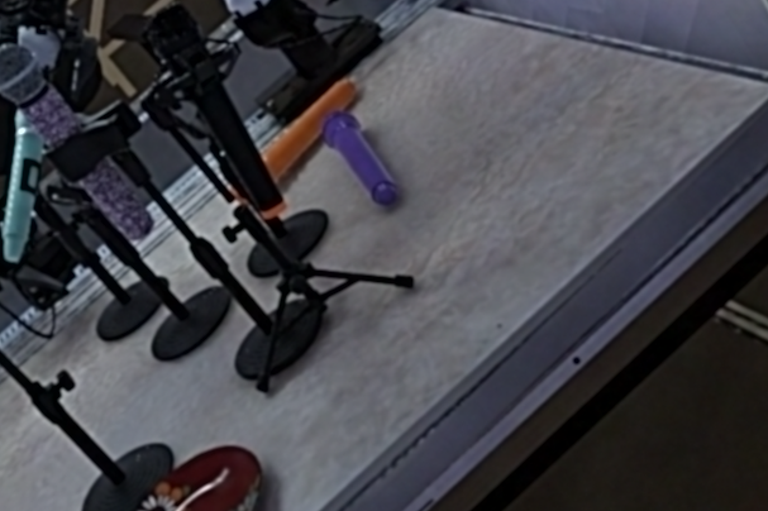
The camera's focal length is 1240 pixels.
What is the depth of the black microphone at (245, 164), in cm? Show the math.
Physical span ~ 14.7 cm
Edge pixels: (207, 91), (273, 217)
Span in pixels = sqrt((273 - 207)**2 + (217 - 91)**2) = 142 px
Distance from the camera = focal length * physical span / span in pixels = 1240 * 14.7 / 142 = 128.4 cm
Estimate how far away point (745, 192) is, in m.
1.096
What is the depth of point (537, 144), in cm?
130.4
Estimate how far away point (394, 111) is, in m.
1.583
